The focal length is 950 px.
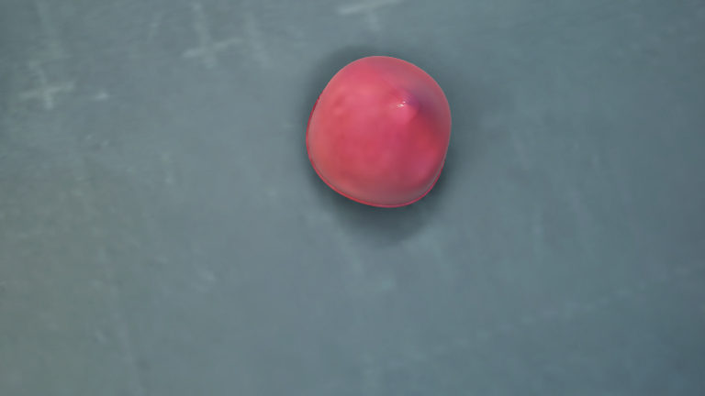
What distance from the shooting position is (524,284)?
0.911ft

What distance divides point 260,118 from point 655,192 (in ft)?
0.389

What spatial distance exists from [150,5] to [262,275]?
8.7cm

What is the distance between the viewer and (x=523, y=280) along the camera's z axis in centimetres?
27.8

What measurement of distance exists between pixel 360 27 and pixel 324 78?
0.061 feet

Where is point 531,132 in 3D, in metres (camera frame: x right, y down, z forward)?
(0.053, -0.019, 0.281)

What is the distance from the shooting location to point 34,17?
28.1 centimetres

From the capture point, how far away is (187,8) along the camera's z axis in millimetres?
282

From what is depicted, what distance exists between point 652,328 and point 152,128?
6.20 inches

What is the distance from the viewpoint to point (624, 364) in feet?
0.907

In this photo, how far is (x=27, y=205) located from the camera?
0.907ft

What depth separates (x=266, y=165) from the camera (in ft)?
0.914

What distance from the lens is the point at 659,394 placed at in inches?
10.87

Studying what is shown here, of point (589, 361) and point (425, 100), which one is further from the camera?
point (589, 361)

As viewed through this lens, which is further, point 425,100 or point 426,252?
point 426,252

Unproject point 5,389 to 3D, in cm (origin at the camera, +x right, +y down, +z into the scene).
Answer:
(-9.9, 5.5, 27.3)

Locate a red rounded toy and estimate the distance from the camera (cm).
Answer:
(384, 131), 23.6 cm
